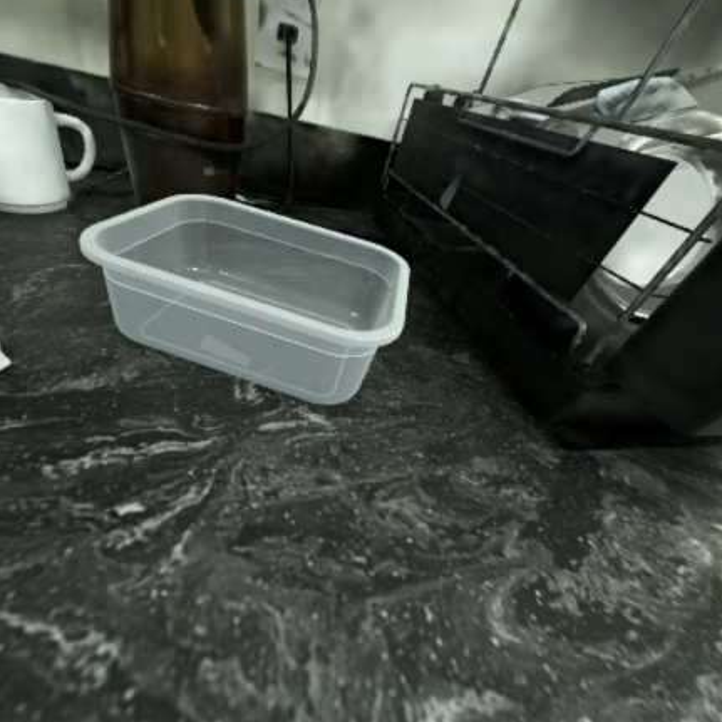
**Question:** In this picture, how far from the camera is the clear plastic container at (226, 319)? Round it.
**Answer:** 0.17 meters.

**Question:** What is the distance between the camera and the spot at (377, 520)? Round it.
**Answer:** 0.17 meters.

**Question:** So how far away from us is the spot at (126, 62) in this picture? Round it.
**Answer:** 0.23 meters.

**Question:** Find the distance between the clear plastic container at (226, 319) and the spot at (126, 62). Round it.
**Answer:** 0.23 meters.

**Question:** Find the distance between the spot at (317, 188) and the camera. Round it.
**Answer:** 0.52 meters.

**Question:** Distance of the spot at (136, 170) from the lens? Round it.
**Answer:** 0.28 meters.

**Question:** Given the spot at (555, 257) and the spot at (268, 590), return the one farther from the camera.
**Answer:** The spot at (555, 257).

